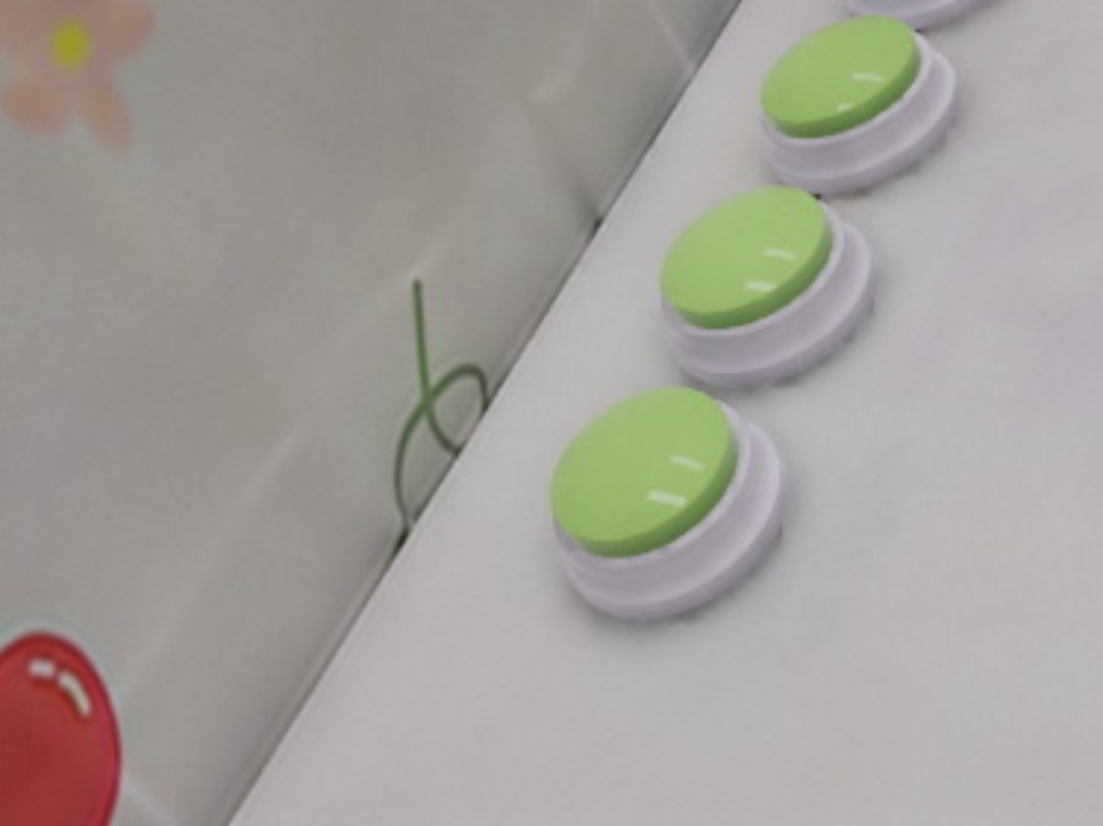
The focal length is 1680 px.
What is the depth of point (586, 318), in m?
0.73
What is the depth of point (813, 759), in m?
0.51
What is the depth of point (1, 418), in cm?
54.3
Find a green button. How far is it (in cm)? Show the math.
Location: (860, 121)
Endpoints: (765, 147), (944, 58)
Size in pixels = √((944 - 765)² + (147 - 58)²) = 200 px
True size ≈ 8.5 cm
Depth = focal length × true size / size in pixels = 1680 × 8.5 / 200 = 71.4 cm
